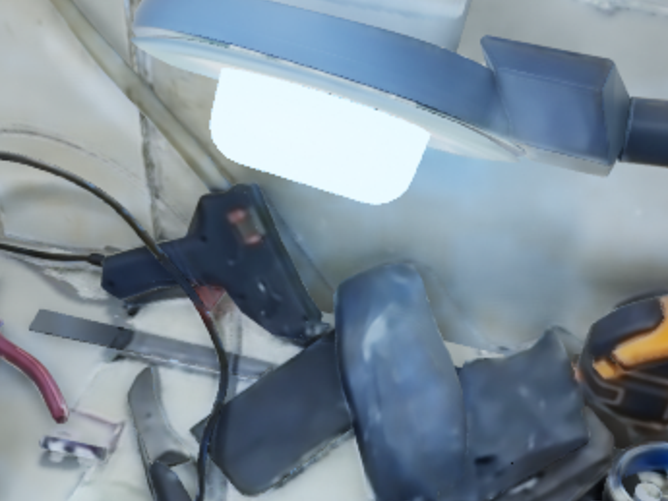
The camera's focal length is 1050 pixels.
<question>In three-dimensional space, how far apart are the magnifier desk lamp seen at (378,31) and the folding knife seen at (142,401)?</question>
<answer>~12.8 in</answer>
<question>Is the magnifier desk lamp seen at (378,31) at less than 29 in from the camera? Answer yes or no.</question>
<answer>yes</answer>
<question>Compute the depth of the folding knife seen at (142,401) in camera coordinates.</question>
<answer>~22.2 in</answer>
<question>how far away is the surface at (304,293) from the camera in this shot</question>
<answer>~22.7 in</answer>
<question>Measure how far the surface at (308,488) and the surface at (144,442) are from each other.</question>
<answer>~3.6 in</answer>
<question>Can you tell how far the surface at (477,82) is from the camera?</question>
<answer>~12.2 in</answer>
